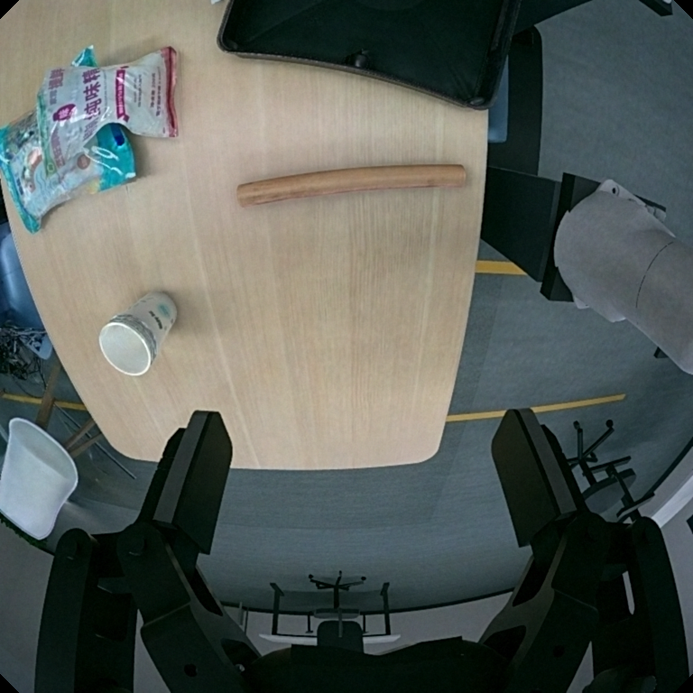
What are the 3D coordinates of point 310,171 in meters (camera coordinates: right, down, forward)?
(-0.038, -0.187, 0.316)

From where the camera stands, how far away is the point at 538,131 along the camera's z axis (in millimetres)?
783

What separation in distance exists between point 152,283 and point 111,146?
0.621 ft

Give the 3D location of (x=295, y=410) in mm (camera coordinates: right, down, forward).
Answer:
(-80, 100, 507)

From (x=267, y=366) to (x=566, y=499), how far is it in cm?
43.1

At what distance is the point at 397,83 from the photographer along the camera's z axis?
25.2 cm

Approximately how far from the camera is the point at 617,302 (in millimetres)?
266

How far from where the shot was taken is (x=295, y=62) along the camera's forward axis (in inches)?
9.52

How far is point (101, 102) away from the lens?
0.19 metres

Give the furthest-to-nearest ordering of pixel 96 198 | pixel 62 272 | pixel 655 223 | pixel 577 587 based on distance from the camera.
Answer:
pixel 62 272 → pixel 96 198 → pixel 655 223 → pixel 577 587

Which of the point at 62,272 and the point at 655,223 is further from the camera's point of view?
the point at 62,272

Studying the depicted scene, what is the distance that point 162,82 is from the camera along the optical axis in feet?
0.75

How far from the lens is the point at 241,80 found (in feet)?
0.83

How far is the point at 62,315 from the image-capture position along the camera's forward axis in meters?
0.40

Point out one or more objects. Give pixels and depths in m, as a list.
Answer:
- cup (164, 315): 0.367 m
- wooden rolling pin (362, 180): 0.300 m

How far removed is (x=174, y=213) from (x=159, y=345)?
0.522 feet

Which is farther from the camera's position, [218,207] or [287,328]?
[287,328]

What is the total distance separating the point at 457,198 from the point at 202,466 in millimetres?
365
